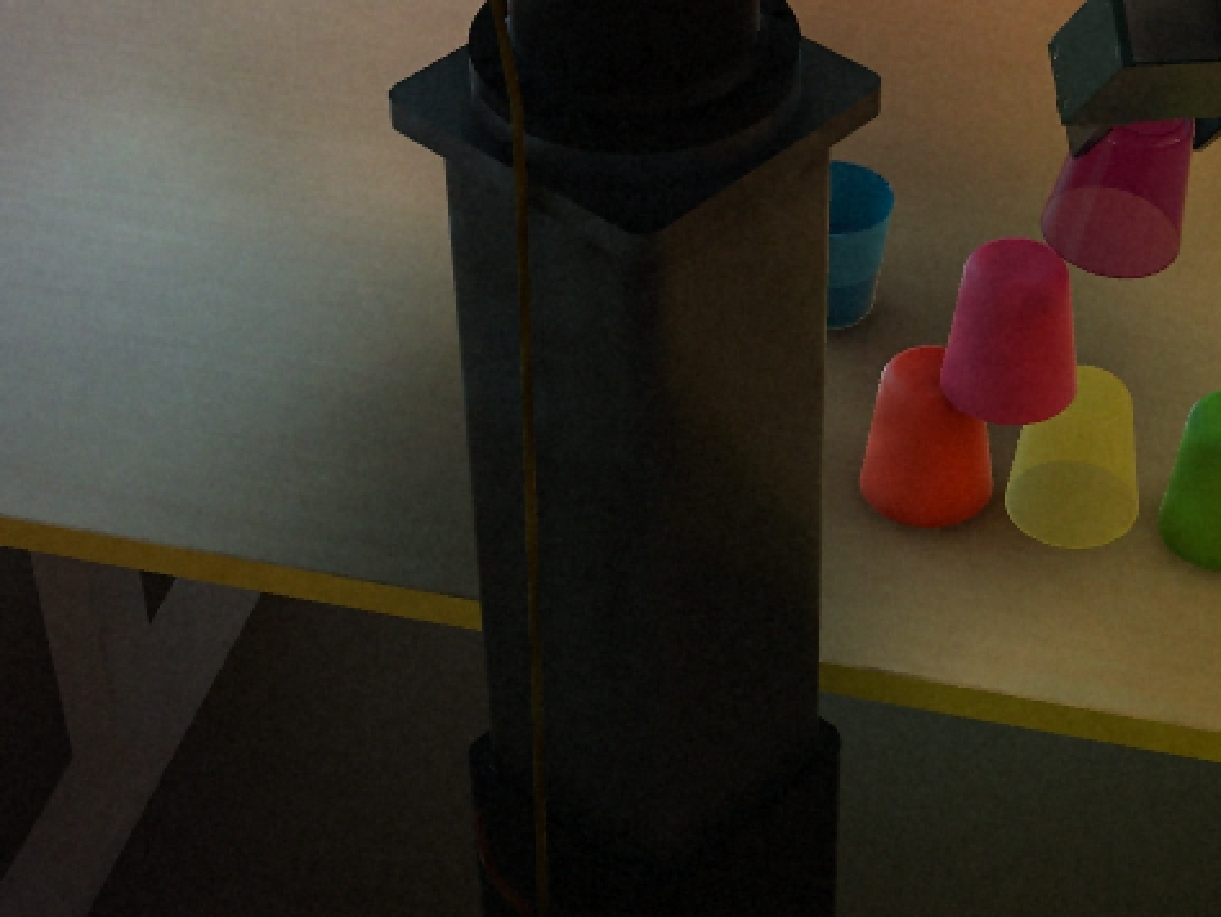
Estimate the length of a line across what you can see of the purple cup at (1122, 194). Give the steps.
True span ≈ 7.1 cm
Endpoints: (1051, 186), (1184, 202)
Apparent span = √((1184 − 1051)² + (202 − 186)²) = 134 px
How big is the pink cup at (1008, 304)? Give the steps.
True span ≈ 10.3 cm
Endpoints: (1008, 236), (1008, 425)
Apparent span = 425 − 236 = 189 px
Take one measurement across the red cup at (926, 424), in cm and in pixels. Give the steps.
True span ≈ 10.4 cm
Endpoints: (926, 345), (926, 528)
Apparent span = 528 − 345 = 183 px
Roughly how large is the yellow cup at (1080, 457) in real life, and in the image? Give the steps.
True span ≈ 6.8 cm
Endpoints: (1014, 457), (1135, 457)
Apparent span = 1135 − 1014 = 121 px
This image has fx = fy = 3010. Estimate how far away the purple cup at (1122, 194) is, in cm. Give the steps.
Distance from the camera = focal length × true span ÷ apparent span = 3010 × 7.1 ÷ 134 = 159.5 cm
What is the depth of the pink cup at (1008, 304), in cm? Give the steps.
Distance from the camera = focal length × true span ÷ apparent span = 3010 × 10.3 ÷ 189 = 164.0 cm
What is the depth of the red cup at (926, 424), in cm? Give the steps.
Distance from the camera = focal length × true span ÷ apparent span = 3010 × 10.4 ÷ 183 = 171.1 cm
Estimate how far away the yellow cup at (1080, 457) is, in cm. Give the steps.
Distance from the camera = focal length × true span ÷ apparent span = 3010 × 6.8 ÷ 121 = 169.2 cm
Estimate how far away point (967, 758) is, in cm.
259.2
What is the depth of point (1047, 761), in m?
2.59
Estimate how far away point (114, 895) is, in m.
2.46
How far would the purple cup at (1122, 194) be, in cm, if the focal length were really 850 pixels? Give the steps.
Distance from the camera = focal length × true span ÷ apparent span = 850 × 7.1 ÷ 134 = 45.0 cm
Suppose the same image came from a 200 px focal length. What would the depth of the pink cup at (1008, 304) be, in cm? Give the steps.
Distance from the camera = focal length × true span ÷ apparent span = 200 × 10.3 ÷ 189 = 10.9 cm
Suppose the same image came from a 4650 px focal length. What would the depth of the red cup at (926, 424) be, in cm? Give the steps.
Distance from the camera = focal length × true span ÷ apparent span = 4650 × 10.4 ÷ 183 = 264.3 cm
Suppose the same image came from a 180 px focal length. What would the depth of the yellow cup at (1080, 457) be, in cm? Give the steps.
Distance from the camera = focal length × true span ÷ apparent span = 180 × 6.8 ÷ 121 = 10.1 cm
